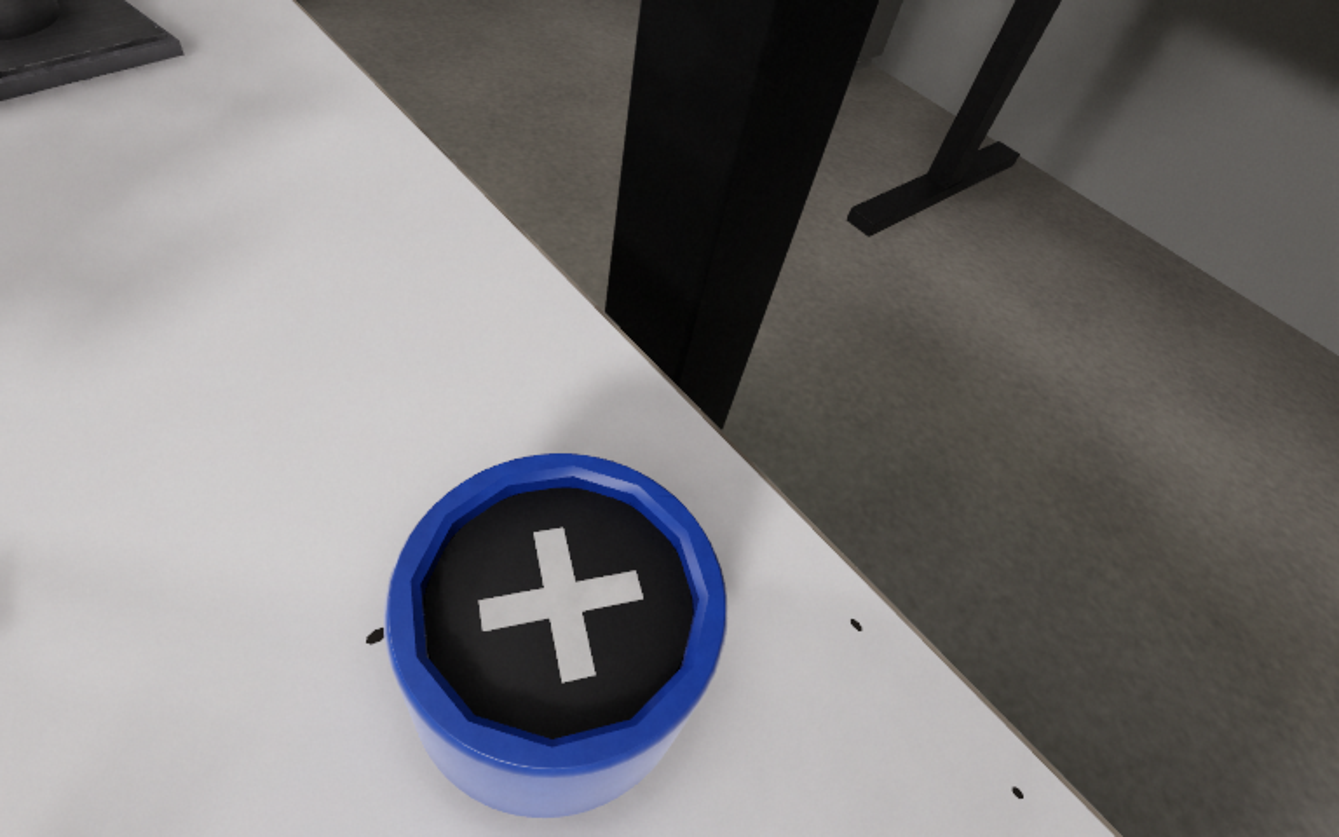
For the blue cylindrical ring, the width is fifty-nine millimetres.
The depth of the blue cylindrical ring is one hundred thirty-five millimetres.
